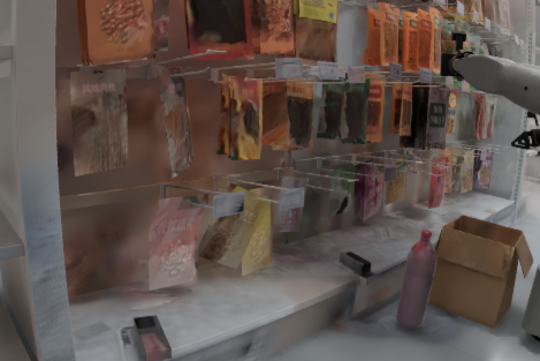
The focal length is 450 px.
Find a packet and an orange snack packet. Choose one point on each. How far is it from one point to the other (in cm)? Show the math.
Packet: pixel (109, 100), depth ≈ 93.0 cm
Orange snack packet: pixel (389, 32), depth ≈ 142.9 cm
Difference in the image plane ≈ 93.7 cm
Depth difference = 142.9 - 93.0 = 49.9 cm
Total distance = √(difference in the image plane² + depth difference²) = √(93.7² + 49.9²) = 106.2 cm
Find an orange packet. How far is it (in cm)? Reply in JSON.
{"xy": [119, 19], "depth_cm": 79.7}
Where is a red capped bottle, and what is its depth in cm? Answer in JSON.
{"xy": [418, 270], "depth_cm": 114.4}
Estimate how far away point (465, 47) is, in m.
1.529
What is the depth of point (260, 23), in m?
1.060
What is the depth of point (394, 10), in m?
1.447
